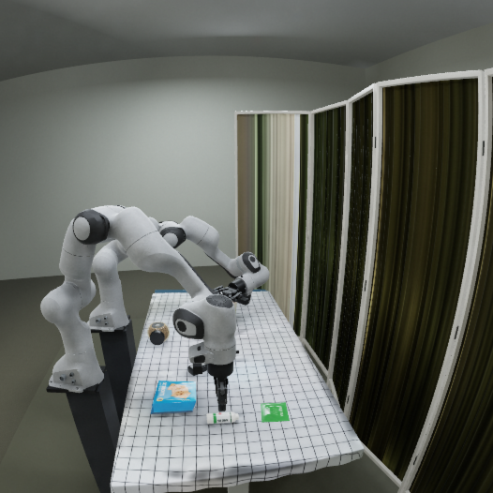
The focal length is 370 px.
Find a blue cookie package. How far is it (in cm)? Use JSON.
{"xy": [178, 400], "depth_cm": 114.0}
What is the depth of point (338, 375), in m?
2.176
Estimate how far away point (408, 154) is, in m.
1.249
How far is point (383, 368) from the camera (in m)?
1.580
